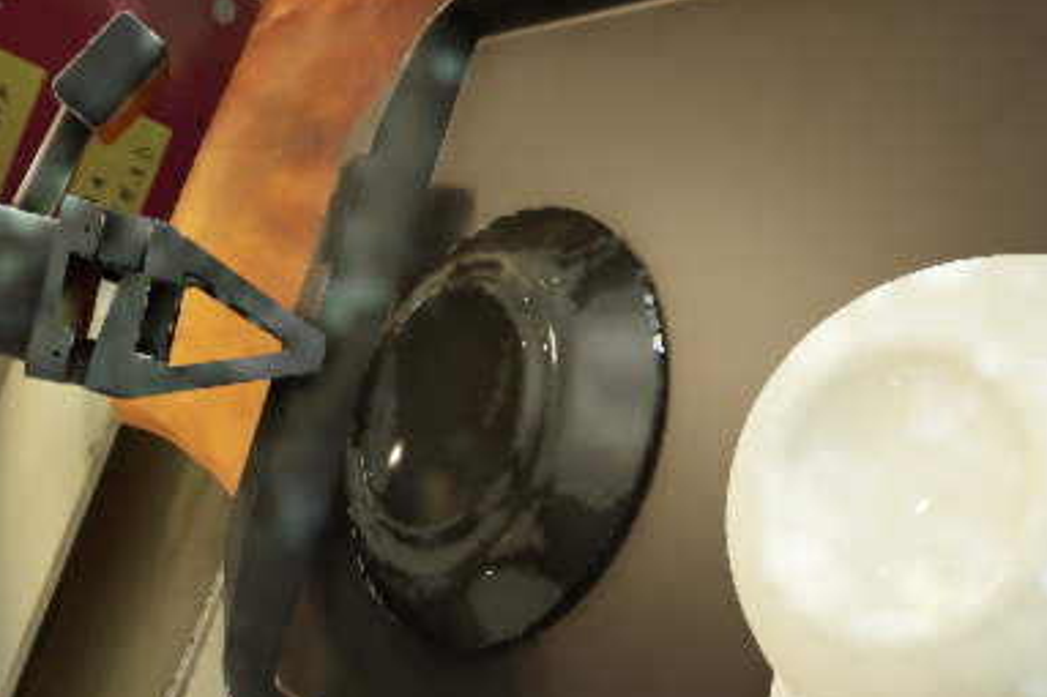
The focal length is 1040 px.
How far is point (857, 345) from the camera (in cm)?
16.6
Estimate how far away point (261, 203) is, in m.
0.66
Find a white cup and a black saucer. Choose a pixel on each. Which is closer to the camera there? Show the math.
White cup: pixel (933, 463), depth: about 15.3 cm
Black saucer: pixel (526, 496), depth: about 30.5 cm
Depths: 15.3 < 30.5
Closer to the camera: white cup
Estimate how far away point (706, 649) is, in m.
0.27
